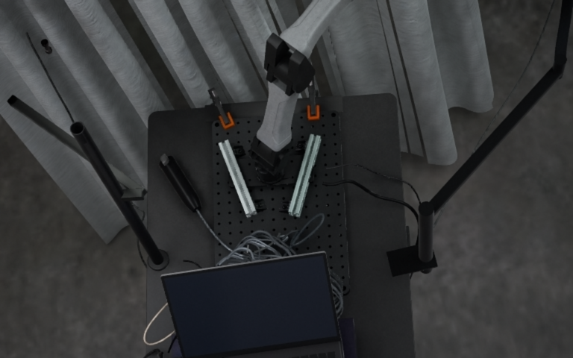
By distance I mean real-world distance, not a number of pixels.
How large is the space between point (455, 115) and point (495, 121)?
0.120m

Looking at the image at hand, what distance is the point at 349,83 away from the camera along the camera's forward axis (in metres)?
3.403

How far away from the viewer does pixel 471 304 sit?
362.8 cm

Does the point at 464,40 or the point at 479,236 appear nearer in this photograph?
the point at 464,40

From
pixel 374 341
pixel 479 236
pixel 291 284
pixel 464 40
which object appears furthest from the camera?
pixel 479 236

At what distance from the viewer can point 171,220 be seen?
2957 millimetres

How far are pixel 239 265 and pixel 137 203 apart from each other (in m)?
1.149

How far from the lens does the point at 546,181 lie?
12.258 feet

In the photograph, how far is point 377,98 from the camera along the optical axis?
3.013 meters

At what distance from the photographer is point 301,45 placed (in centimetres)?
255.8

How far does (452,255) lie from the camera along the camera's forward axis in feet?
12.092

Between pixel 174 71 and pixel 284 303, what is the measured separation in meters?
0.807

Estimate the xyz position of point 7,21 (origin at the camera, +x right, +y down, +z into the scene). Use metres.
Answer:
(-0.612, -0.346, 2.759)

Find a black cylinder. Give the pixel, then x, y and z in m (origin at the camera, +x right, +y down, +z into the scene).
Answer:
[169, 168], at (-0.275, -0.025, 2.963)

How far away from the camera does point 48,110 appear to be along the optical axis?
10.012ft

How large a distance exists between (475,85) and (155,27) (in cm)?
112.3

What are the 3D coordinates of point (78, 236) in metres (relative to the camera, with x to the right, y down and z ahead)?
(-0.632, 0.173, 3.826)

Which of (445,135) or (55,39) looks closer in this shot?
(55,39)
